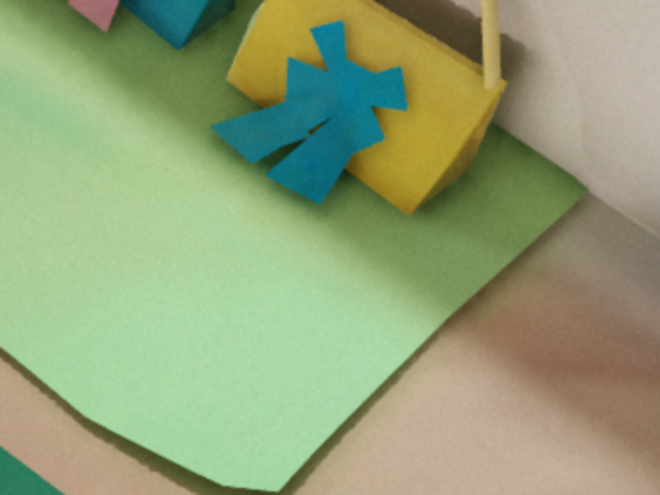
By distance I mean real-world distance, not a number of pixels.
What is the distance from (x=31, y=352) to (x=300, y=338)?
10.5 cm

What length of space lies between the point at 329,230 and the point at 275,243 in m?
0.02

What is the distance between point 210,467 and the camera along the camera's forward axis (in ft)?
5.74

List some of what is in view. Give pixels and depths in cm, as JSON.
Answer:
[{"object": "yellow mini paper handbag", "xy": [424, 90], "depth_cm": 185.4}]

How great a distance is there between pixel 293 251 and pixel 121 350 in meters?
0.09

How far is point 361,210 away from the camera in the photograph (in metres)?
1.86

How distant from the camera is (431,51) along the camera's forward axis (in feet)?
6.08

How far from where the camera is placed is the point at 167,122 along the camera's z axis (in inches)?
74.31

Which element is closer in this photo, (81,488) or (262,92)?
(81,488)

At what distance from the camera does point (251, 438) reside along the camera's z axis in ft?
5.78

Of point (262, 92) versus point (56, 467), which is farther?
point (262, 92)

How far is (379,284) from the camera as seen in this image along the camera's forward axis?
1830 millimetres

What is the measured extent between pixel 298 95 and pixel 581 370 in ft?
0.57

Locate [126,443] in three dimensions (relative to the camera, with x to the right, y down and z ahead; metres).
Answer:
(-0.078, 0.075, 1.767)

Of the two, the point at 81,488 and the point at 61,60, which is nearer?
the point at 81,488

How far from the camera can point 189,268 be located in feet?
6.00

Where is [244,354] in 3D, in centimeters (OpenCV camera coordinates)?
(-3.3, 4.2, 179.6)

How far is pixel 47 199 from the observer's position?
6.073 feet
